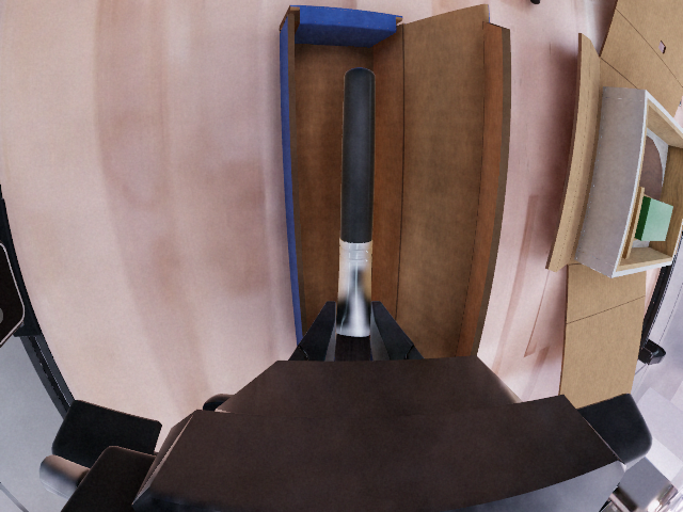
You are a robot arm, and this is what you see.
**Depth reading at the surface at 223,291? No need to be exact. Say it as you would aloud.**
sixteen centimetres

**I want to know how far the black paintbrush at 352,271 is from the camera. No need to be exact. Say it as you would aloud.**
thirteen centimetres

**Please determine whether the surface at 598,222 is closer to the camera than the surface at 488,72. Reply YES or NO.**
NO

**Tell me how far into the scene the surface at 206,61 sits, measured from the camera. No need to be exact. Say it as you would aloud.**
twelve centimetres

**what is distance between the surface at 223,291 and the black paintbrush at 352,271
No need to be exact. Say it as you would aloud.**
seven centimetres

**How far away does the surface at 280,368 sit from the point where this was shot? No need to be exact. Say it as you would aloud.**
four centimetres

